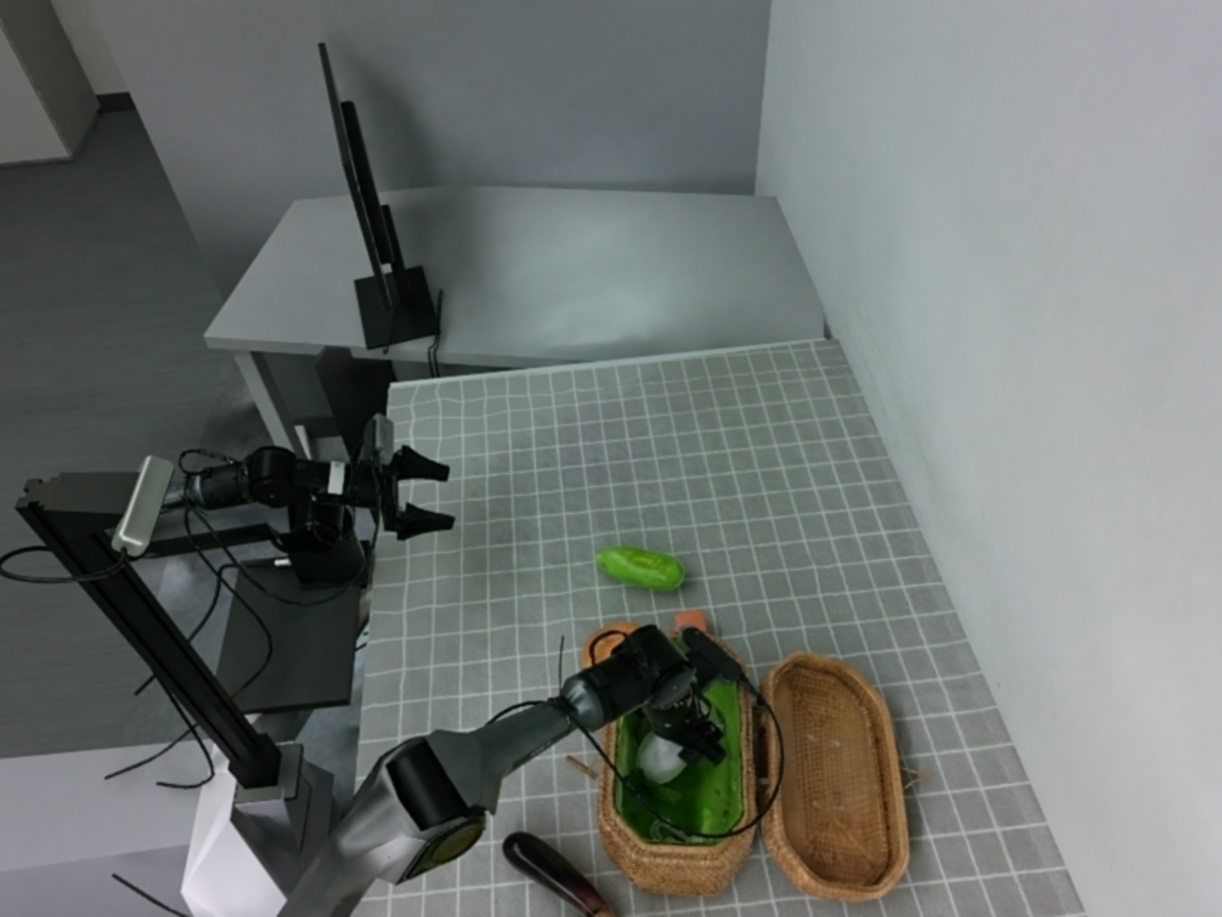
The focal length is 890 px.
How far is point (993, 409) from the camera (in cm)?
104.9
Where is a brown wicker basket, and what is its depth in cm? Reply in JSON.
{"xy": [843, 758], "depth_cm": 105.0}
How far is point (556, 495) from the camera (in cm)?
139.5
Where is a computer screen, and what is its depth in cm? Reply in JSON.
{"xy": [377, 234], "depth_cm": 155.9}
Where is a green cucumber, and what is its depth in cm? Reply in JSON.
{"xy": [649, 575], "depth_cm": 124.2}
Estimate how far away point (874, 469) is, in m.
1.395
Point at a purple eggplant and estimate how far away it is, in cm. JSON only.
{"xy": [535, 854], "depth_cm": 99.0}
